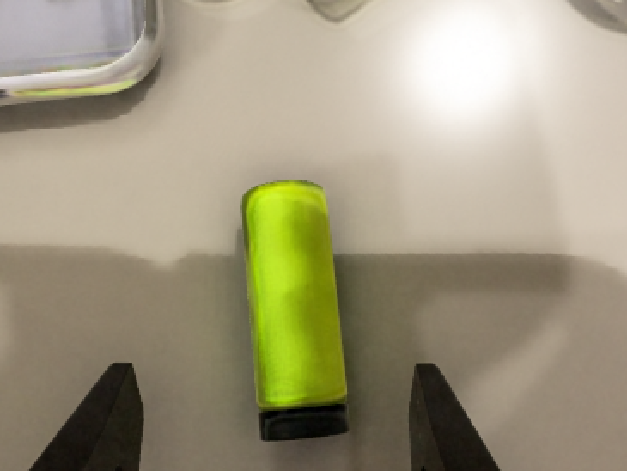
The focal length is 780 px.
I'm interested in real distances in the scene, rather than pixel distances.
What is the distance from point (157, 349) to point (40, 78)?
0.06m

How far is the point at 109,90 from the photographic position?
0.17 meters

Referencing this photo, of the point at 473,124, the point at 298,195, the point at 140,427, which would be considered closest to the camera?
the point at 140,427

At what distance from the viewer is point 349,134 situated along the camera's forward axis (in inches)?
6.69

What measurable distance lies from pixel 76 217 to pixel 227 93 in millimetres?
42

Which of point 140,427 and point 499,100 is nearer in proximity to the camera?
point 140,427

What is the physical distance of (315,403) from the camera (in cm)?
14.2

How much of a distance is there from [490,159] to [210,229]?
6.2 cm

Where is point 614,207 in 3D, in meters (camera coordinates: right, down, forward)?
(0.064, -0.006, 0.166)

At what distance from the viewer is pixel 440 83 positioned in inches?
6.78

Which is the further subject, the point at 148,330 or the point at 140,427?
the point at 148,330

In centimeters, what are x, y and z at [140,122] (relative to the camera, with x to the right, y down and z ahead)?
(-3.8, -2.5, 17.1)

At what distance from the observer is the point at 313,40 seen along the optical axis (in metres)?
0.17

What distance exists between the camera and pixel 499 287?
0.535 ft

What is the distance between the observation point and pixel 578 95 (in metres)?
0.17

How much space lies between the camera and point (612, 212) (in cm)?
16.6

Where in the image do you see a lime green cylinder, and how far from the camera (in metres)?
(286, 394), 0.142 metres

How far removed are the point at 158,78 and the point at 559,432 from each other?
0.11 metres
